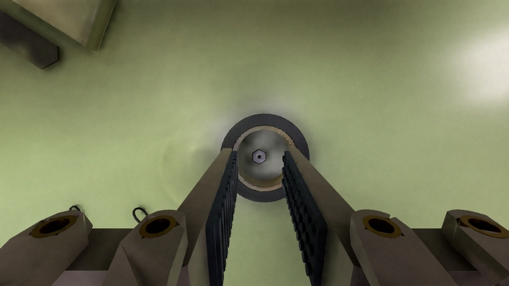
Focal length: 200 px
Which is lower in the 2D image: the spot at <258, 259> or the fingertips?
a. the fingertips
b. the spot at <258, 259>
b. the spot at <258, 259>

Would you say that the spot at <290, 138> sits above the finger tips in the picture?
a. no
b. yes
b. yes

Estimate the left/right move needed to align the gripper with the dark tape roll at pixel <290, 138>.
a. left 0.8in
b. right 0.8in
b. right 0.8in

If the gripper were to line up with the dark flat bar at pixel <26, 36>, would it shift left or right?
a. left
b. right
a. left

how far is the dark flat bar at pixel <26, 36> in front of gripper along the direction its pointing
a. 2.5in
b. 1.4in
a. 2.5in

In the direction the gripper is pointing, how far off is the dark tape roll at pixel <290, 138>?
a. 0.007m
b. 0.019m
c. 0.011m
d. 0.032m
d. 0.032m

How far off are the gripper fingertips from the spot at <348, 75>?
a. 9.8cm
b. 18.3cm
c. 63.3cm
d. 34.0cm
a. 9.8cm

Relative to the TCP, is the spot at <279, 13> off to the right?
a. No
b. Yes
b. Yes

